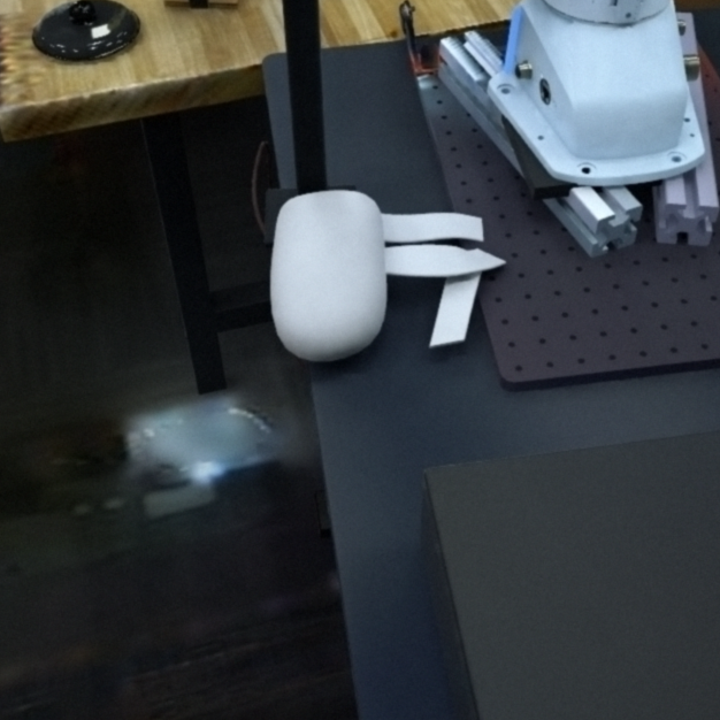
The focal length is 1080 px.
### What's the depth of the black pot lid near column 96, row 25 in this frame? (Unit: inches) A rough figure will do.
Roughly 47 inches.

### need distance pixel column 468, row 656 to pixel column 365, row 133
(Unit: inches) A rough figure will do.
Roughly 24 inches.

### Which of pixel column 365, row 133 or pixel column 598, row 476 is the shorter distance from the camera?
Pixel column 598, row 476.

